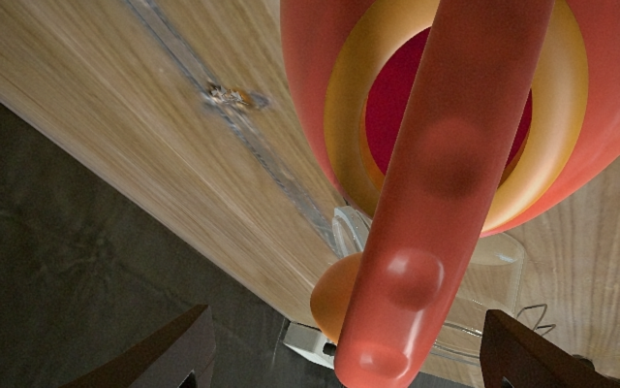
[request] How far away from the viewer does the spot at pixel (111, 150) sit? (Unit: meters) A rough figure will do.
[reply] 0.47
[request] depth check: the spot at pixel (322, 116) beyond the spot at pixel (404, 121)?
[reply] yes
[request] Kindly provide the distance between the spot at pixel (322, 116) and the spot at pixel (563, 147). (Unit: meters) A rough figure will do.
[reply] 0.05
